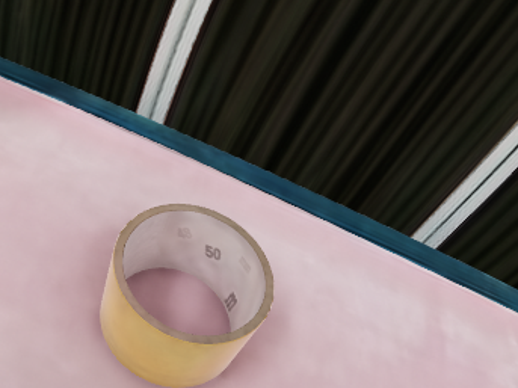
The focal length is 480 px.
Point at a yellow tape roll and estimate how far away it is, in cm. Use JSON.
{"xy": [189, 231], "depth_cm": 26.9}
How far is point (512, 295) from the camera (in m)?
0.474
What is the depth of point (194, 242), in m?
0.277
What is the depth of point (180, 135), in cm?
37.6
